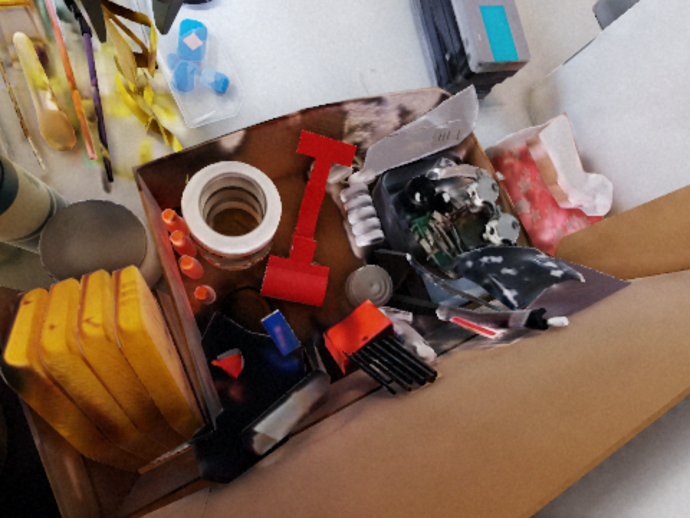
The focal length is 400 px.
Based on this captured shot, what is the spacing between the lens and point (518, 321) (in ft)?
0.909

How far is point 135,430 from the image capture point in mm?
271

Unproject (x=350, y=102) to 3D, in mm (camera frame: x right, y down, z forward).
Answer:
(5, -140, 364)

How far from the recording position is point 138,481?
0.332 metres

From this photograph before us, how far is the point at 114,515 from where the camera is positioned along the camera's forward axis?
27.9 cm

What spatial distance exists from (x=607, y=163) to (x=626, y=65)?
0.100 m

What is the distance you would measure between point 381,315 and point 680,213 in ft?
0.740

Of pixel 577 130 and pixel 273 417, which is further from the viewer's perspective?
pixel 577 130

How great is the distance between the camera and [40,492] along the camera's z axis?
0.331 m

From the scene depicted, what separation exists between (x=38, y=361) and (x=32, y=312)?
38mm

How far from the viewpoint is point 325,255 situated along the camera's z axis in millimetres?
412

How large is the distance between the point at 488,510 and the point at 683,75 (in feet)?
1.357

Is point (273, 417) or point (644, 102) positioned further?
point (644, 102)

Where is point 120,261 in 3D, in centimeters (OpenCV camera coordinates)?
(-15.9, 0.1, 29.8)

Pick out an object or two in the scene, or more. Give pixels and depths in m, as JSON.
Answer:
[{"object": "black screwdriver", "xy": [99, 114], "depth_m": 0.369}, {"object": "dark rectangular box", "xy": [442, 15], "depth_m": 0.432}, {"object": "yellow sponges", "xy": [158, 361], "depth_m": 0.245}, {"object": "yellow sponge", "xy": [107, 347], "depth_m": 0.230}, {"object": "white tape roll", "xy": [216, 180], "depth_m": 0.331}, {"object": "crumpled yellow strip", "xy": [130, 58], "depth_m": 0.344}]

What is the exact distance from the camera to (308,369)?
392 millimetres

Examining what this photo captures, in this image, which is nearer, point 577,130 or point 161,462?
point 161,462

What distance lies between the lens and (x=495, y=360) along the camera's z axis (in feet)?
0.833
